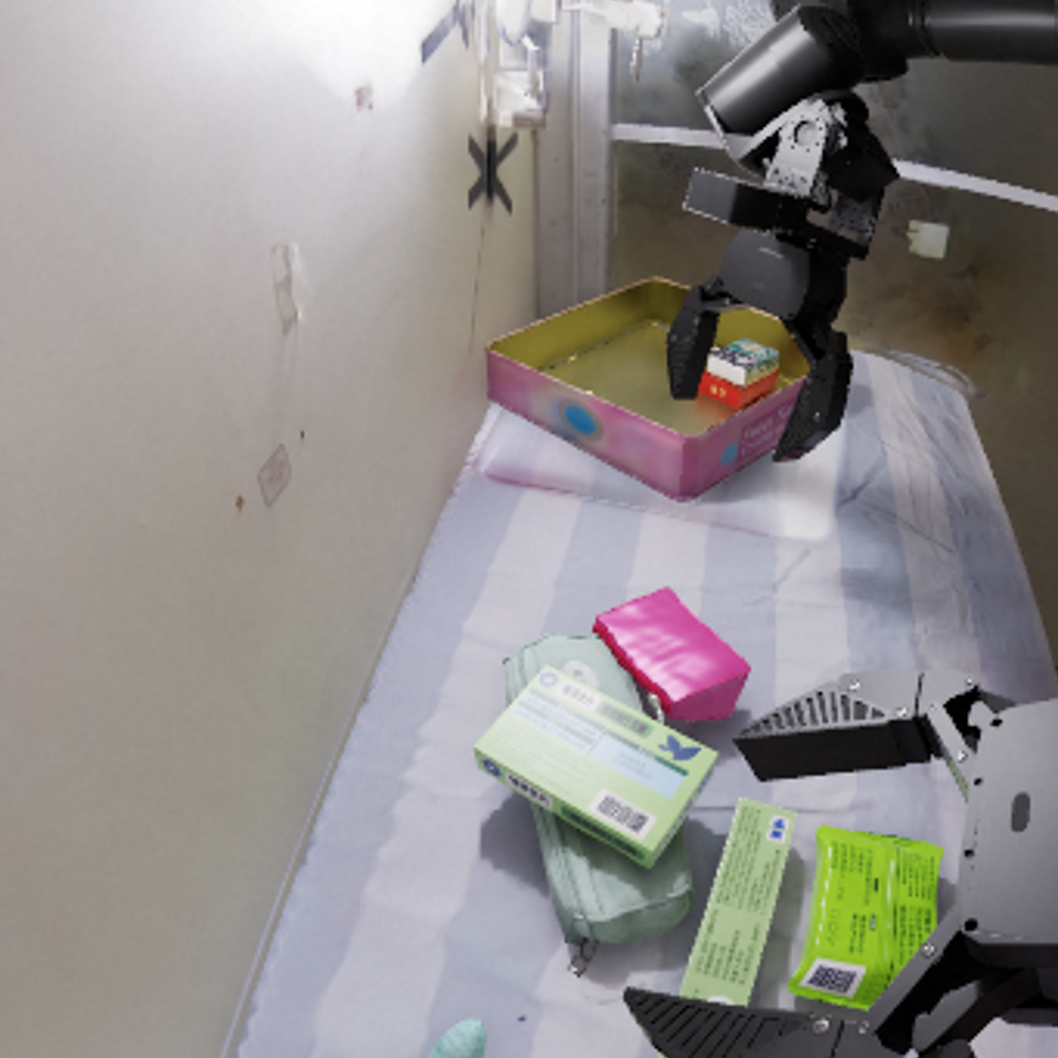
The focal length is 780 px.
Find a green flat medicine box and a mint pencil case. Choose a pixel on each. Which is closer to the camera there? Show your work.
Green flat medicine box: pixel (550, 736), depth ~ 45.3 cm
Mint pencil case: pixel (628, 904), depth ~ 40.4 cm
Comparison: 40.4 < 45.3
Closer: mint pencil case
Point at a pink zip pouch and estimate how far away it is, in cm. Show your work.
Location: (646, 637)
Edges: (636, 599), (722, 719)
Span in pixels = sqrt((722 - 636)**2 + (719 - 599)**2) = 148 px
True span ~ 10.4 cm
Depth = focal length * true span / span in pixels = 780 * 10.4 / 148 = 54.8 cm
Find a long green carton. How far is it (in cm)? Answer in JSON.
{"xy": [761, 857], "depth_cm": 42.0}
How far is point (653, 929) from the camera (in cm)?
41.3
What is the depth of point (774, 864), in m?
0.417
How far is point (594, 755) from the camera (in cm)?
44.3
